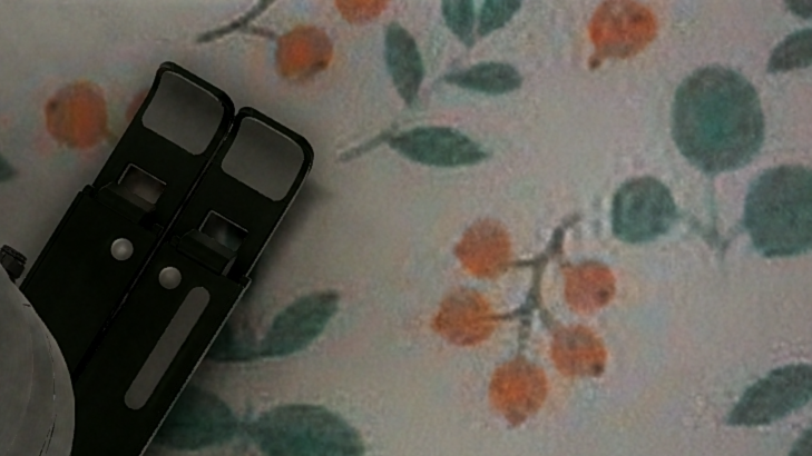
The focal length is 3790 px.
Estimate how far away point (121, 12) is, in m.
1.280
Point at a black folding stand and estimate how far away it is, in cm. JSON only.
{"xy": [194, 273], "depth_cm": 124.2}
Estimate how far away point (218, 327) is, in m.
1.238
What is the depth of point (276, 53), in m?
1.273
